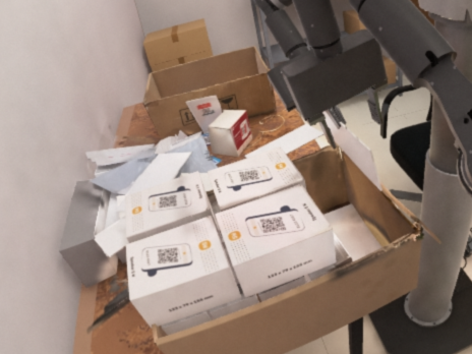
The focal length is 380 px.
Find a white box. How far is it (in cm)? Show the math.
Pixel: (248, 179)
Edge pixels: (214, 194), (296, 167)
Span in the image = sqrt((296 - 214)^2 + (194 - 167)^2) = 86 px
True span ≈ 15.4 cm
Distance = focal length * true span / span in the image = 380 * 15.4 / 86 = 68.0 cm
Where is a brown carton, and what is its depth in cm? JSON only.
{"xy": [382, 278], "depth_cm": 63.1}
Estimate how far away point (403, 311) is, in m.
1.50
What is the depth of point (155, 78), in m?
1.56
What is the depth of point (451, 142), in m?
0.94
